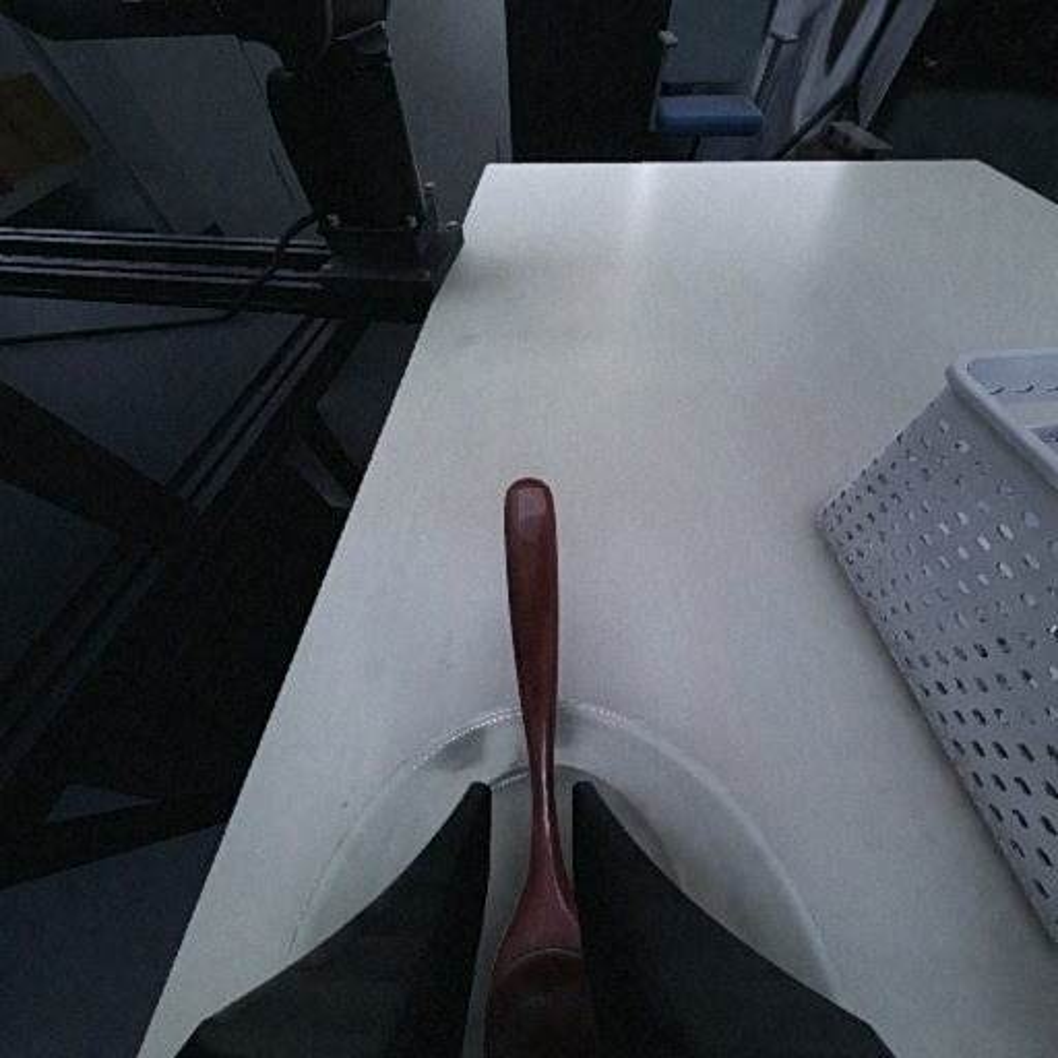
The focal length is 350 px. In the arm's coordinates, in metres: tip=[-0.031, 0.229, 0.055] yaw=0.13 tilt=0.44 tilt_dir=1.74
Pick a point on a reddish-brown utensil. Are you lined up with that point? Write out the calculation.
Reddish-brown utensil: at (550, 1013)
Going straight down, the gripper lands at: (532, 792)
Error right in the picture ≈ 0.004 m
Error up in the picture ≈ -0.051 m
Picture right, in the arm's axes = (cos(yaw), sin(yaw)) = (cos(0.13), sin(0.13)) = (0.992, 0.130)
Picture up, in the arm's axes = (-sin(yaw), cos(yaw)) = (-0.130, 0.992)
Move = error right × picture right + error up × picture up = 0.004 × (0.992, 0.130) + (-0.051) × (-0.130, 0.992) = (0.011, -0.050) m
Goal = tip + move = (-0.031, 0.229) + (0.011, -0.050) = (-0.020, 0.179) m
Length of the move = √(0.011² + (-0.050)²) = 0.051 m
Lined up (within 0.02 m)? 0.051 ≥ 0.02, so no
